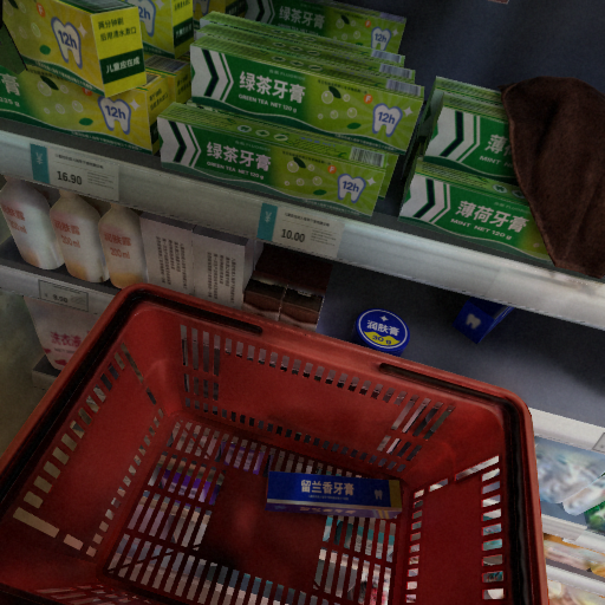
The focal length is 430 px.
Give the depth of the green box at column 468, row 124 relative to the camera. In cm, please. Tell me briefly.
32.1 centimeters from the camera.
What's the z-distance of the red plastic basket at column 271, row 534 from the camera (cm)? Tell me briefly.
It's roughly 58.1 centimeters from the lens.
How far off is the dark brown box at column 262, row 288 from whoever took this picture (cm)? Tell me briefly.
Its depth is about 50.0 centimeters.
What's the camera depth reading for the lime box at column 296, row 95 (cm)? Tell me briefly.
The camera is 33.8 centimeters from the lime box at column 296, row 95.
Point column 203, row 324: more than 110 centimeters from the lens or not?
nope
